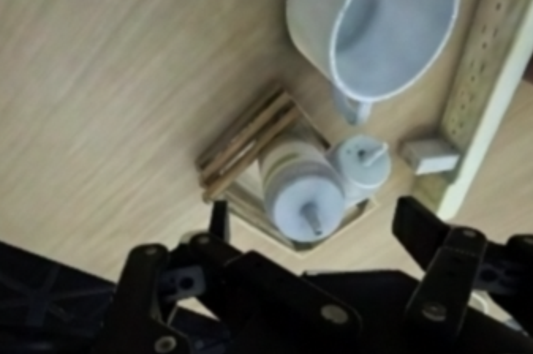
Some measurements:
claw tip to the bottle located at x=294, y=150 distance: 1.6 inches
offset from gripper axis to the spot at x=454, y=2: right by 3.2 inches; up by 3.9 inches
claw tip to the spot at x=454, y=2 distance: 5.4 inches
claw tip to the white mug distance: 6.6 inches
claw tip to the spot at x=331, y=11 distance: 4.1 inches
